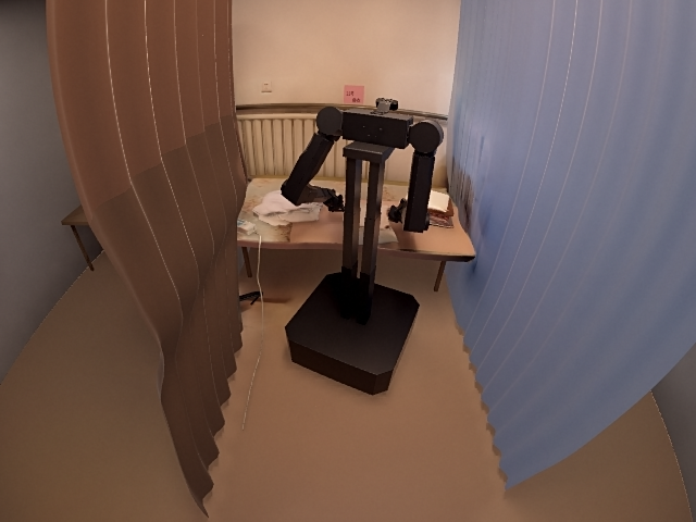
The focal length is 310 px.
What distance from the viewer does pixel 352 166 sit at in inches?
44.98

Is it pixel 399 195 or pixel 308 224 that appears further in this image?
pixel 399 195

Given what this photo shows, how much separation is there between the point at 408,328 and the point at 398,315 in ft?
0.34

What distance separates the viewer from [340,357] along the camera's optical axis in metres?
1.45

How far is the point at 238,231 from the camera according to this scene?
1.68 m

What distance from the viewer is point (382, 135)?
110.9cm

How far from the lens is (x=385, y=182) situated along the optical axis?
7.575ft

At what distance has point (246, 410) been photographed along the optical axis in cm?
141.6

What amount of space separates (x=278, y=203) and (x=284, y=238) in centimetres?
28.7

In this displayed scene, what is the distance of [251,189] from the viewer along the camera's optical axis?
2.14 metres

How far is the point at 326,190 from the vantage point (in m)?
1.64

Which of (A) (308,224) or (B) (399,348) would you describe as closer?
(B) (399,348)

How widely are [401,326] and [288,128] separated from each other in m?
1.63

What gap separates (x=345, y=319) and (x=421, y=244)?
1.900ft

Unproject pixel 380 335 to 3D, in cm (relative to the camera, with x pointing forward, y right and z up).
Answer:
(156.6, 16.6, -38.5)

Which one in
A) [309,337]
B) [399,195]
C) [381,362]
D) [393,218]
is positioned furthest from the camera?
[399,195]

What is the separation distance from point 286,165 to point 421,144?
1520 mm

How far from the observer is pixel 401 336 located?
5.125ft

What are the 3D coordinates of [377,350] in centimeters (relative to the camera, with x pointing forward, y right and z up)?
(148.8, 14.8, -44.5)

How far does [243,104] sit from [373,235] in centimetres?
162.3

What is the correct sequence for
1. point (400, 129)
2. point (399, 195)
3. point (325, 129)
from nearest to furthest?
point (400, 129), point (325, 129), point (399, 195)

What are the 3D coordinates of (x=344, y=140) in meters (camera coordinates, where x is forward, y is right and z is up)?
(2.200, -0.028, 0.899)

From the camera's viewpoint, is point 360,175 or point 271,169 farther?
point 271,169
